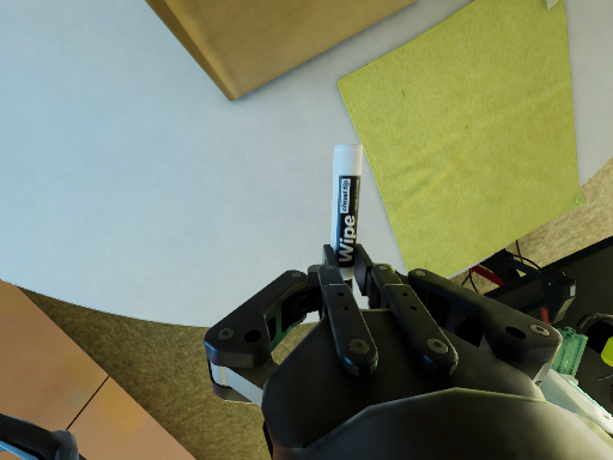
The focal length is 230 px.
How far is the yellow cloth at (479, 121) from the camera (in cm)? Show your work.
Real size ~ 35.4 cm
Opposite edges: (442, 21), (523, 235)
Apparent size = sqrt((523 - 442)**2 + (235 - 21)**2) = 229 px
Depth = focal length * real size / apparent size = 230 * 35.4 / 229 = 35.6 cm
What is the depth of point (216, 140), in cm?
30.1
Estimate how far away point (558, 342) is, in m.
0.080
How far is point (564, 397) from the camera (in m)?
0.373
